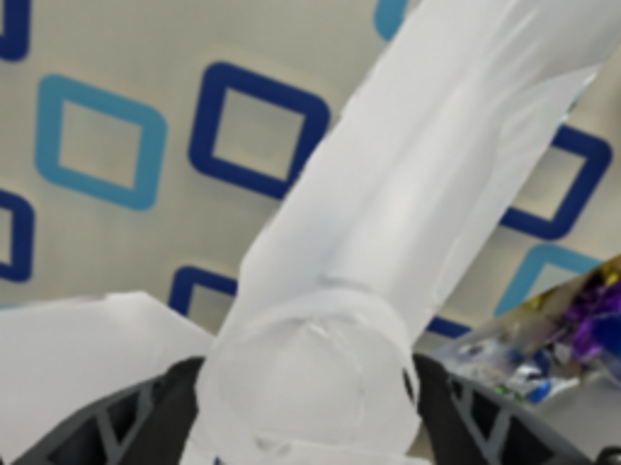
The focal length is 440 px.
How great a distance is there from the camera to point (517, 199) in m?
0.183

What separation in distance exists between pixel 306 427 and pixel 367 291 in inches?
2.13

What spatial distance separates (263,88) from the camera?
18.2 cm

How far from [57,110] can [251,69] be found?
7.9cm

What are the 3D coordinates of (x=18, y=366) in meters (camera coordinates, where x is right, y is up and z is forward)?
(-0.102, -0.049, 0.151)

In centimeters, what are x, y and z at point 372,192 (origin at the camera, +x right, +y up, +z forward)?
(1.7, 0.9, 12.2)

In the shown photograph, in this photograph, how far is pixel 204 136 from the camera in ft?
0.615

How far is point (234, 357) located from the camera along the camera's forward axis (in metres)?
0.139

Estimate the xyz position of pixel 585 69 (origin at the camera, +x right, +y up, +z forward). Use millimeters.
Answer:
(86, 48, 145)

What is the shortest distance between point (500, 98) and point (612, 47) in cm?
4.1

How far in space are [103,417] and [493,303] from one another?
0.541ft

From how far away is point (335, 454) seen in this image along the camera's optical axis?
12.9cm

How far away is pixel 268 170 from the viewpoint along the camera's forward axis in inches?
7.42

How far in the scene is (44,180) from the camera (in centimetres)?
19.7

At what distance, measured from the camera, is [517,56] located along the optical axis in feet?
0.441

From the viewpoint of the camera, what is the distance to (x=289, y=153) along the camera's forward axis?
0.611 ft

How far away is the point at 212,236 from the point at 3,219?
0.302ft
